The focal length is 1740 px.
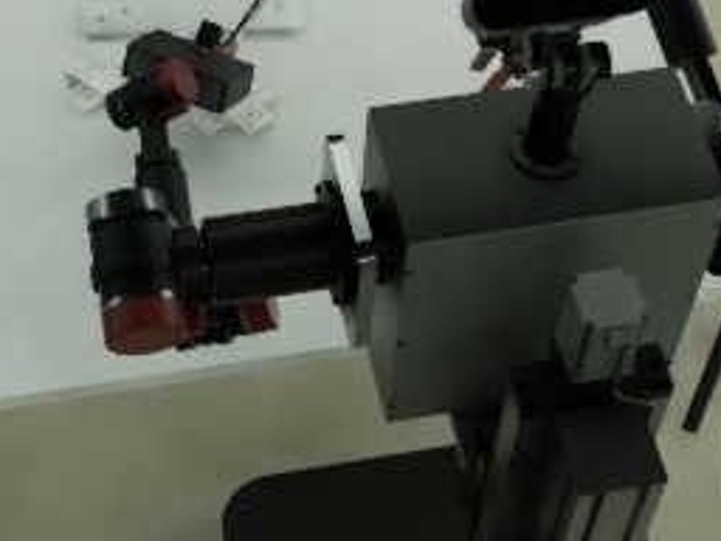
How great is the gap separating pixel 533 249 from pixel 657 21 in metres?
0.57

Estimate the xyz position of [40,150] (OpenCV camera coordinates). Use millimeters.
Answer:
(-411, -154, 2224)

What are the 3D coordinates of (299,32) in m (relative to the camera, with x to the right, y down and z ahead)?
(-0.082, -0.324, 2.365)

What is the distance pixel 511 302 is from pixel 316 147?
704 mm

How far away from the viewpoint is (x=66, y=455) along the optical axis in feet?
9.25

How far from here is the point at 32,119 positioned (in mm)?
2253

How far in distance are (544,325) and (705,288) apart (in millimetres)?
565

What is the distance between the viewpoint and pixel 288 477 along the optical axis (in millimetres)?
2465

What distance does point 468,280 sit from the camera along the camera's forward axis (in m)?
1.55

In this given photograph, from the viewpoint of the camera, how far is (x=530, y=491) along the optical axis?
1.63 meters

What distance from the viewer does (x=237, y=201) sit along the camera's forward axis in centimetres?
219.3

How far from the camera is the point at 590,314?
4.700ft

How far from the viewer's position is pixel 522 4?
1437 mm

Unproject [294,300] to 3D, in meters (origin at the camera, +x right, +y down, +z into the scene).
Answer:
(-0.080, 0.036, 2.111)

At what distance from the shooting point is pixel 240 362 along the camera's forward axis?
6.747ft

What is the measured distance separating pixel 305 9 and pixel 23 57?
389 millimetres
